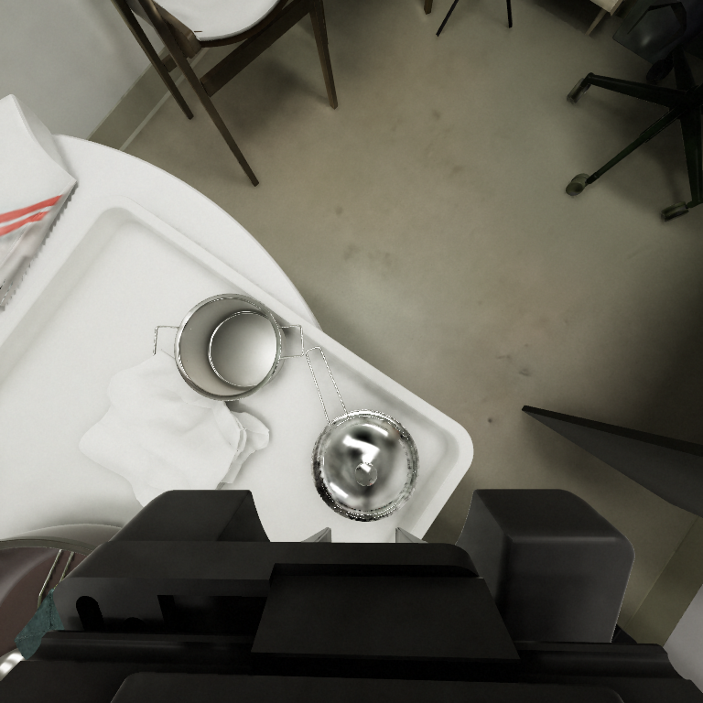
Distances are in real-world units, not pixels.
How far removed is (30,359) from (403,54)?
1703 mm

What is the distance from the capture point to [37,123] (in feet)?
0.843

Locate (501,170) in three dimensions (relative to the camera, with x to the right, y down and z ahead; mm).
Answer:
(663, -801, 1028)

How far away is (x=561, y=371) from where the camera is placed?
971 mm

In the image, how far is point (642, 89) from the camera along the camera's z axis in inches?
35.21

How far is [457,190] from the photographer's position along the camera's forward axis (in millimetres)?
1025

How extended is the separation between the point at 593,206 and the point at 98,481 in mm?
1714

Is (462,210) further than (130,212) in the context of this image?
Yes

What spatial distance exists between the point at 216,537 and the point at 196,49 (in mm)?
1055

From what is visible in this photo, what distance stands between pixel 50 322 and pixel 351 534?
0.391m

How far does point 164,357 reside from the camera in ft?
0.684

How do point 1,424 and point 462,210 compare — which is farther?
point 462,210

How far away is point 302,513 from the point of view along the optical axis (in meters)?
0.239

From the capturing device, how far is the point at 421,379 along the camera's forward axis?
975 millimetres

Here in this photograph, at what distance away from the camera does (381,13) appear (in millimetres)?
1083

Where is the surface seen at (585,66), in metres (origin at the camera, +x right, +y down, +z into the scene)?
(1.063, -1.296, 1.055)
